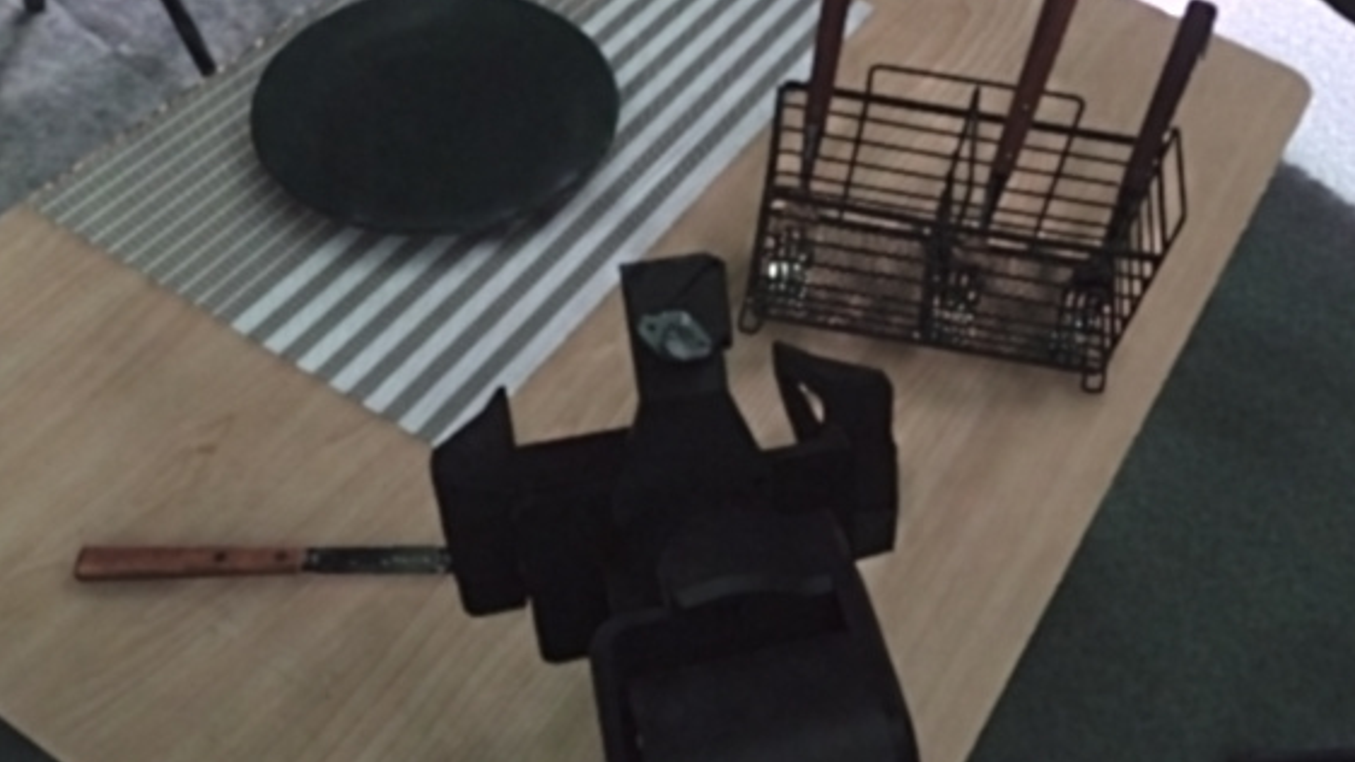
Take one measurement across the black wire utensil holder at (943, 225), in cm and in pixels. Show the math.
Real size ≈ 19.7 cm
Edges: (762, 188), (1165, 257)
Apparent size = √((1165 - 762)² + (257 - 188)²) = 409 px
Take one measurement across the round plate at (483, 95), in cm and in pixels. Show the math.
Real size ≈ 21.0 cm
Edges: (251, 110), (619, 110)
Apparent size = 619 - 251 = 368 px
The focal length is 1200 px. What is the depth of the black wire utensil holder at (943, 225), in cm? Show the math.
Depth = focal length · real size / apparent size = 1200 · 19.7 / 409 = 57.8 cm
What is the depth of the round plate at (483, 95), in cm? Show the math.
Depth = focal length · real size / apparent size = 1200 · 21.0 / 368 = 68.5 cm
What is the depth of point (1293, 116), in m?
0.854
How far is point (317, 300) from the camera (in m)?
0.659
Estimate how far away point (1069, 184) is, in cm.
78.7
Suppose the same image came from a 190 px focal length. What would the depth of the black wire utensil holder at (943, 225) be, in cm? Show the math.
Depth = focal length · real size / apparent size = 190 · 19.7 / 409 = 9.2 cm
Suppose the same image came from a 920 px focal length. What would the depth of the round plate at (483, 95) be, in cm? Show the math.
Depth = focal length · real size / apparent size = 920 · 21.0 / 368 = 52.5 cm
